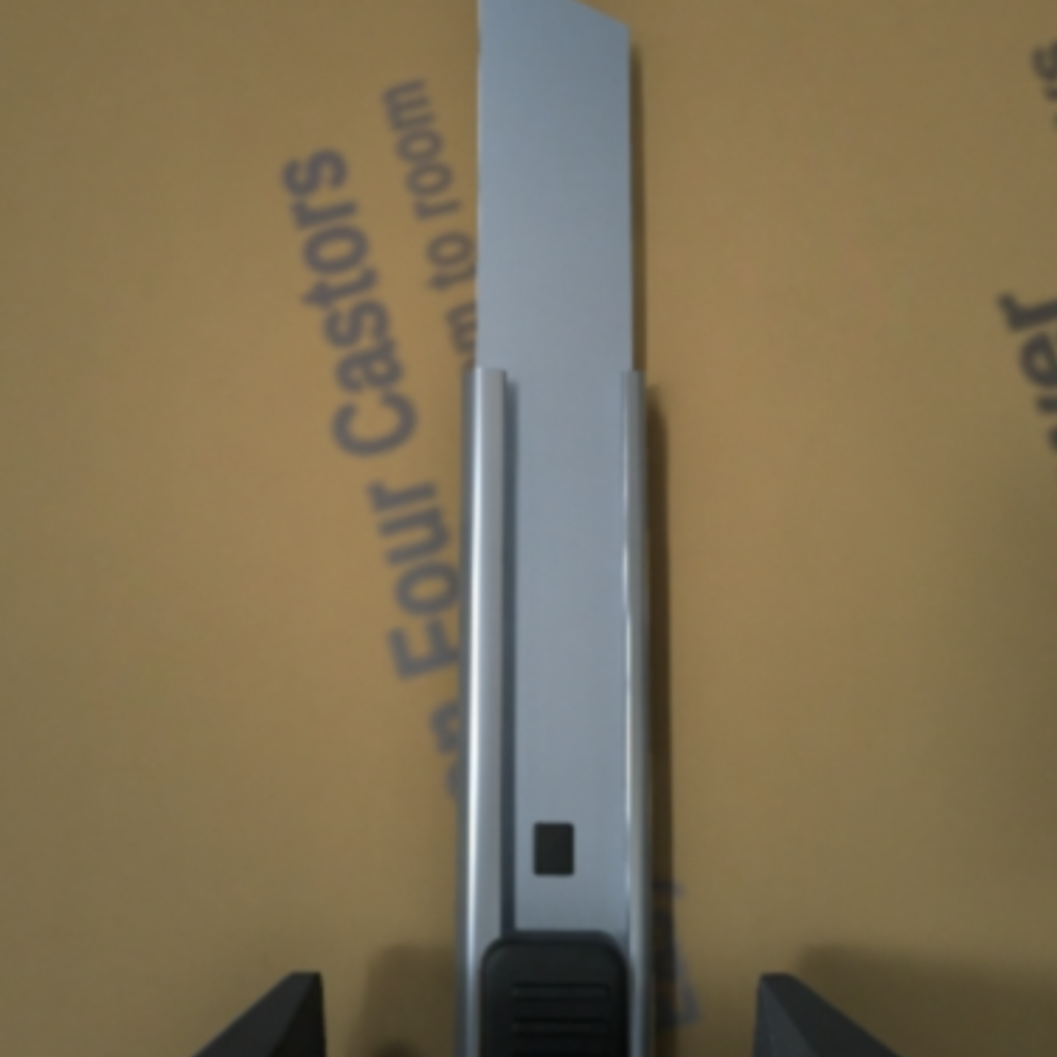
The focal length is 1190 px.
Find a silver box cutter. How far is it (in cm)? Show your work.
Pixel: (588, 619)
Endpoints: (458, 563), (648, 563)
Span in the image = 648 - 458 = 190 px
Real span ~ 1.9 cm
Depth = focal length * real span / span in the image = 1190 * 1.9 / 190 = 11.9 cm
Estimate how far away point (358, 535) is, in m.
0.124
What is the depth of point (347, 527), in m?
0.124
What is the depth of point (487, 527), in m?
0.118
